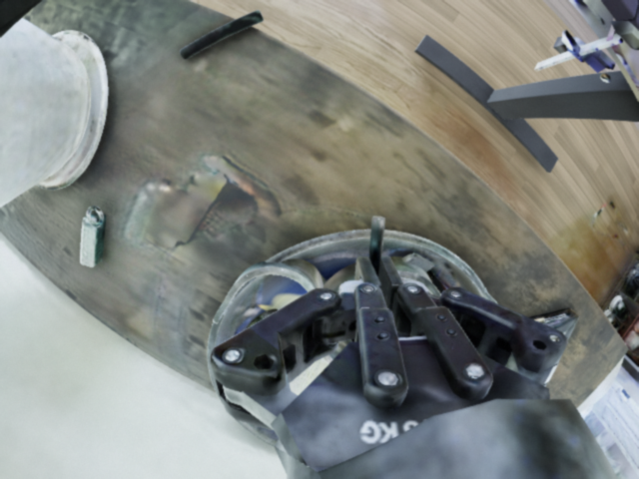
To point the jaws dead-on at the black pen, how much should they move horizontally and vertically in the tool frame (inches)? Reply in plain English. The end effector points straight at the black pen after shifting 4.3 inches to the left and 6.3 inches up.
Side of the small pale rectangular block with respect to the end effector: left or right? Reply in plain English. With the gripper as reference, the small pale rectangular block sits to the left.
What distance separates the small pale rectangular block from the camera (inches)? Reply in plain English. The camera depth at the small pale rectangular block is 9.5 inches.
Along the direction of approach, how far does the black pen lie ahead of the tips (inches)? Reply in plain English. The approach depth from the fingertips to the black pen is about 3.0 inches.
